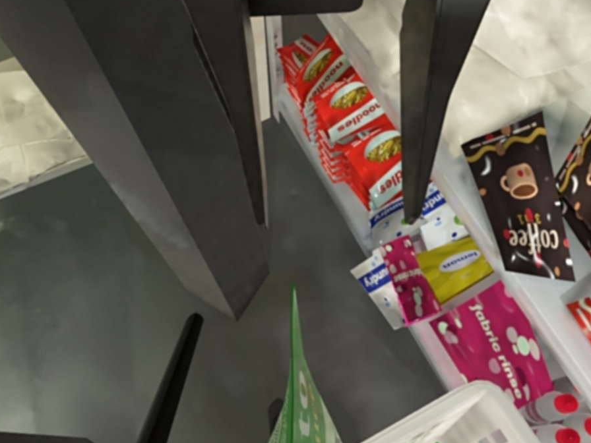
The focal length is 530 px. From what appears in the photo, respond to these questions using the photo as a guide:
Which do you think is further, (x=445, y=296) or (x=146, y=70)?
(x=445, y=296)

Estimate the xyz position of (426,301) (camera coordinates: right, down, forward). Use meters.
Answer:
(0.246, 0.151, 0.987)

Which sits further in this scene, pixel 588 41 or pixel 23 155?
pixel 23 155

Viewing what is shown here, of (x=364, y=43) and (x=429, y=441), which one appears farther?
(x=364, y=43)

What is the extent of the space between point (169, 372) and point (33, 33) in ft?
2.432

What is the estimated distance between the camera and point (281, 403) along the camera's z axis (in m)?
1.107

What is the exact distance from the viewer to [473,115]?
662mm

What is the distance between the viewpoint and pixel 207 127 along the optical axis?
628 mm

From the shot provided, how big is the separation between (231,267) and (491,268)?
0.500 m

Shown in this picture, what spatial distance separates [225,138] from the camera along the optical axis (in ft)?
2.250

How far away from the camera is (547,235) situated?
60.9cm

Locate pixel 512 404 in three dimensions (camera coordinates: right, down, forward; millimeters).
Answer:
(186, 157, 451)

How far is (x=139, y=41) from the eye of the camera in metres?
0.446

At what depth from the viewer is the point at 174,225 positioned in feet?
2.431

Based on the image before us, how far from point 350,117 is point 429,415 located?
2.242 ft

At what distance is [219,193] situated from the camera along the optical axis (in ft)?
2.481

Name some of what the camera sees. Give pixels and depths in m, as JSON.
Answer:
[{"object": "dark brown coffee sachets", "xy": [527, 240], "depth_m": 0.604}, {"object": "white plastic basket", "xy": [469, 422], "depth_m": 0.526}, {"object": "green tomato sauce pouch", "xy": [295, 439], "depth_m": 0.130}]

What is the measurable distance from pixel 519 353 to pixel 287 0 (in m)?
0.923
